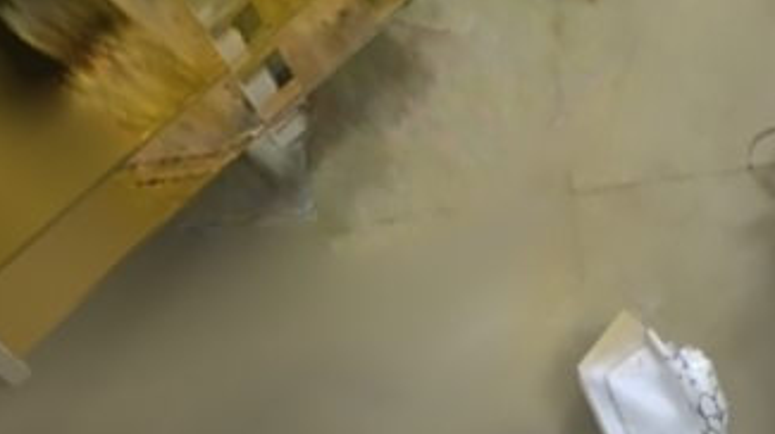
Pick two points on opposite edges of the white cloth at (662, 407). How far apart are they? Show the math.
Real span ≈ 15.6 cm
Edges: (627, 422), (719, 384)
Apparent span = sqrt((719 - 627)^2 + (422 - 384)^2) = 100 px
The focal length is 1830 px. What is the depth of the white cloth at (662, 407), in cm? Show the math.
Distance from the camera = focal length * real span / apparent span = 1830 * 15.6 / 100 = 285.5 cm
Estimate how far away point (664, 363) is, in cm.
289.6
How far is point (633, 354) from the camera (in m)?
2.949
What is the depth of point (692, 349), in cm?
291.1
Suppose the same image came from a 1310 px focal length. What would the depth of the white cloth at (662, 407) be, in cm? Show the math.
Distance from the camera = focal length * real span / apparent span = 1310 * 15.6 / 100 = 204.4 cm
